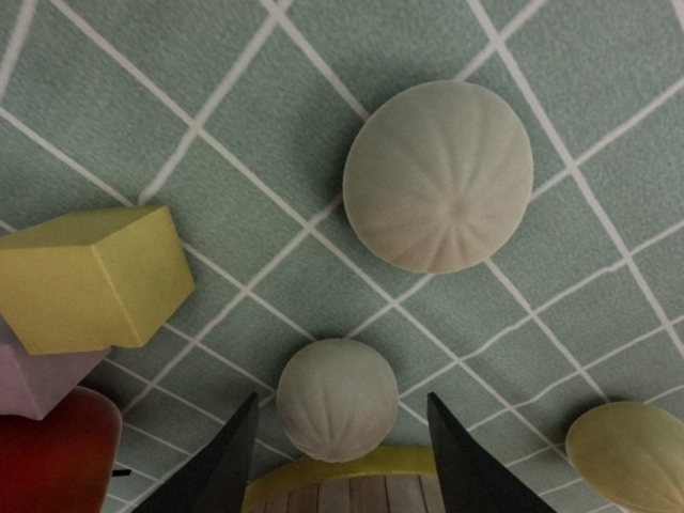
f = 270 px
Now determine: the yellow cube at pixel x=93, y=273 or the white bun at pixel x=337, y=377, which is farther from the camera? the white bun
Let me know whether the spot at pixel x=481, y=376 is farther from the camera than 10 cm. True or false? true
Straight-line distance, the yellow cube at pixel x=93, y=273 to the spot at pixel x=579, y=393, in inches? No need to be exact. about 8 in
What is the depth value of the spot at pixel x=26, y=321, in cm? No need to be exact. about 8 cm
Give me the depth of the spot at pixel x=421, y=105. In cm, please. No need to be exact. about 6 cm
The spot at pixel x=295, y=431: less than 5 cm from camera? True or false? false
